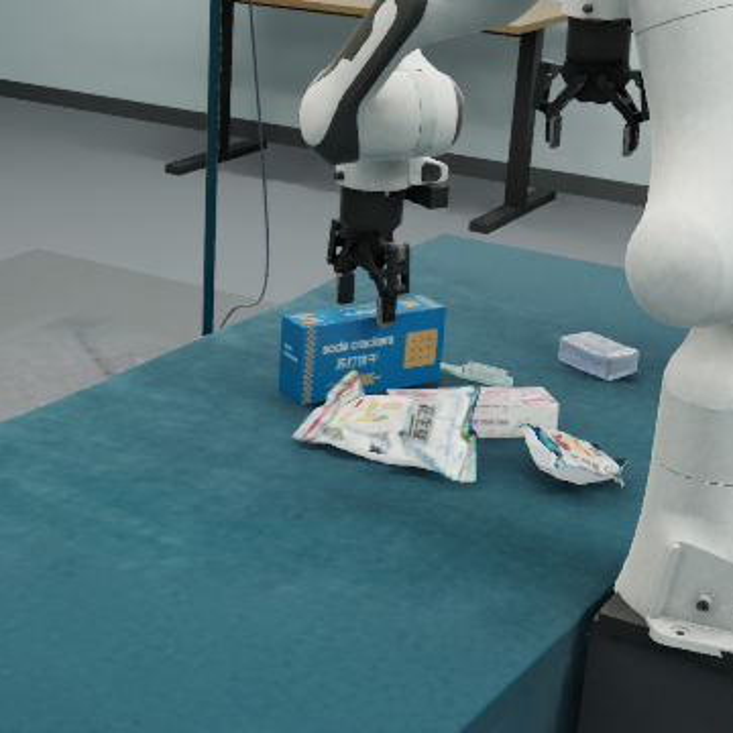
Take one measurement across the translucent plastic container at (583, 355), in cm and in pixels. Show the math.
Actual size ≈ 10.3 cm
Edge pixels: (560, 340), (636, 370)
Apparent size = √((636 − 560)² + (370 − 340)²) = 82 px
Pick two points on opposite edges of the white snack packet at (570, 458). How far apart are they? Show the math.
Actual size ≈ 10.3 cm
Edge pixels: (527, 443), (620, 476)
Apparent size = √((620 − 527)² + (476 − 443)²) = 99 px
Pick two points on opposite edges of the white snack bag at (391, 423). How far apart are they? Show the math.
Actual size ≈ 19.2 cm
Edge pixels: (311, 413), (478, 434)
Apparent size = √((478 − 311)² + (434 − 413)²) = 168 px
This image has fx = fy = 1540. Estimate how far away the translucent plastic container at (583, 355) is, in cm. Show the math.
Distance = focal length × actual size / apparent size = 1540 × 10.3 / 82 = 193.4 cm
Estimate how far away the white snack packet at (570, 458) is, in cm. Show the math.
Distance = focal length × actual size / apparent size = 1540 × 10.3 / 99 = 160.2 cm
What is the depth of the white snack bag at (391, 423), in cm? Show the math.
Distance = focal length × actual size / apparent size = 1540 × 19.2 / 168 = 176.0 cm
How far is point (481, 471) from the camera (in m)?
1.67
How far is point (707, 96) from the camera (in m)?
1.23
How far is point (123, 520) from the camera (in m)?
1.53
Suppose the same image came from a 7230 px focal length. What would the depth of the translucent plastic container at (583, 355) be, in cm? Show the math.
Distance = focal length × actual size / apparent size = 7230 × 10.3 / 82 = 908.2 cm
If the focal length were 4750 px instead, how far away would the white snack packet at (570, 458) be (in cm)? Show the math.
Distance = focal length × actual size / apparent size = 4750 × 10.3 / 99 = 494.2 cm
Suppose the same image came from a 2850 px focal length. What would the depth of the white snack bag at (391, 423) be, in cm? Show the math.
Distance = focal length × actual size / apparent size = 2850 × 19.2 / 168 = 325.7 cm
